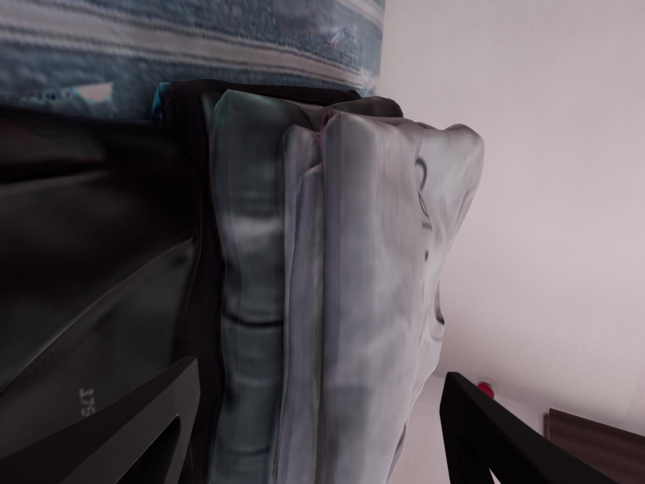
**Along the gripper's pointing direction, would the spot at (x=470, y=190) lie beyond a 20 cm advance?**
Yes

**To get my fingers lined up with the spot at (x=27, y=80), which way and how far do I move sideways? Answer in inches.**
left 4.8

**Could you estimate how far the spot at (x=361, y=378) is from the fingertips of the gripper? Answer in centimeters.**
8.8

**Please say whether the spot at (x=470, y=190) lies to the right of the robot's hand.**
Yes

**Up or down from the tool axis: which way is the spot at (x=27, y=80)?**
up

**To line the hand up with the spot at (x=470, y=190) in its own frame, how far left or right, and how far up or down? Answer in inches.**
right 5.1, down 1.3

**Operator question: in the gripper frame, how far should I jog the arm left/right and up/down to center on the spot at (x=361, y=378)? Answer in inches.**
right 0.7, down 2.2

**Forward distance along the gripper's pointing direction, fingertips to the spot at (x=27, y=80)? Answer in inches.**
3.5

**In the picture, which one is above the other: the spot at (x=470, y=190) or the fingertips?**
The spot at (x=470, y=190)

